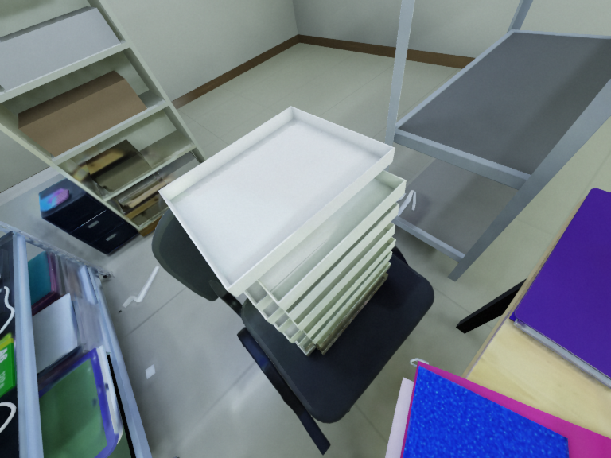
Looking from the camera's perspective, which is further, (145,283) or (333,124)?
(145,283)

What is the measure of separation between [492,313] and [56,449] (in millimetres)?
1453

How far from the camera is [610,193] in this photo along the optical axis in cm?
38.8

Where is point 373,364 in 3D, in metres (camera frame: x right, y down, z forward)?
(0.162, 0.324, 0.542)

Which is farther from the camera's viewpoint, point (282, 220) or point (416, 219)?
point (416, 219)

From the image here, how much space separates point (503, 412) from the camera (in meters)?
0.27

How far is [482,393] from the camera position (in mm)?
283

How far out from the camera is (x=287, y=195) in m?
0.36

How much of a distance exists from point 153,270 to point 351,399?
1.36m

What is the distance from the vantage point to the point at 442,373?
301 millimetres

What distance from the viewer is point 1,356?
69.1cm

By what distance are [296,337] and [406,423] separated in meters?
0.21

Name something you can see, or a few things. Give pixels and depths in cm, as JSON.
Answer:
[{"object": "white bent strip", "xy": [157, 268], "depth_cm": 139.4}, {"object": "magenta card sheet", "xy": [582, 448], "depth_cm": 24.4}, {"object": "white tray", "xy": [230, 195], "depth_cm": 38.3}, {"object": "pale pink card sheet", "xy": [402, 405], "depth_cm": 29.1}]

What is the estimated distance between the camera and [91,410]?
0.78 meters

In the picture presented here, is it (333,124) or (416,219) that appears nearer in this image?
(333,124)

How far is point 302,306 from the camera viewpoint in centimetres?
32.5

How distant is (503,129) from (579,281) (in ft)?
1.84

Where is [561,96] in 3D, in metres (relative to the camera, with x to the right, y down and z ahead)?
(0.811, -0.420, 0.720)
